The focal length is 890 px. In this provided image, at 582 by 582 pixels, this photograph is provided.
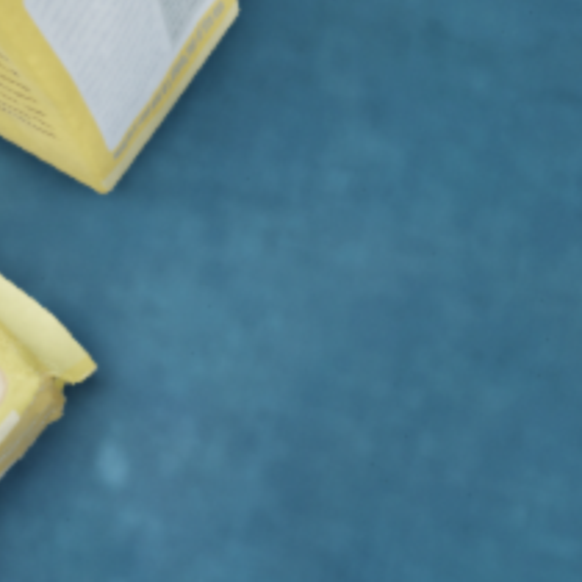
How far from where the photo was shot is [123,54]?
12.56 inches

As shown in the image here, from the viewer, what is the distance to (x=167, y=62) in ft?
1.160

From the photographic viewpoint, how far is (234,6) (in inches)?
15.04

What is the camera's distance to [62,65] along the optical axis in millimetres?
292

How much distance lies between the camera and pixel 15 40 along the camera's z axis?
27.2 cm

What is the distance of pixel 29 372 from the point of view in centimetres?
29.2

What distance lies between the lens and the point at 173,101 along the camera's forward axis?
37.0cm

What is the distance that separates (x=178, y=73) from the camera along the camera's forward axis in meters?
0.364

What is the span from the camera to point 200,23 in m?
0.365
